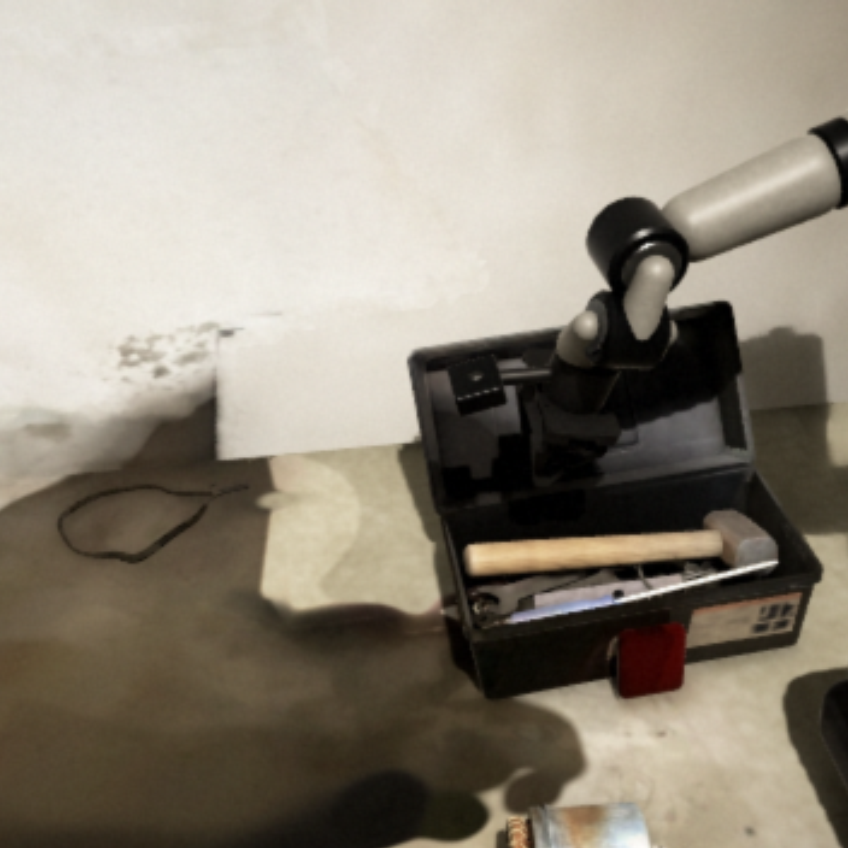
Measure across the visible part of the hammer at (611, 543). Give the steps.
True span ≈ 29.2 cm
Edge pixels: (465, 549), (770, 538)
Span in the image = sqrt((770 - 465)^2 + (549 - 538)^2) = 305 px
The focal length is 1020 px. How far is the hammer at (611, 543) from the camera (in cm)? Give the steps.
Distance = focal length * true span / span in the image = 1020 * 29.2 / 305 = 97.7 cm
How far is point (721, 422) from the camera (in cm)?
110.4
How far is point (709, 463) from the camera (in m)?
1.082
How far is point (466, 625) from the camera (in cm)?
89.3
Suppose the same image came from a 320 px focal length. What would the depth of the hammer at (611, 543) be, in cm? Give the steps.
Distance = focal length * true span / span in the image = 320 * 29.2 / 305 = 30.6 cm
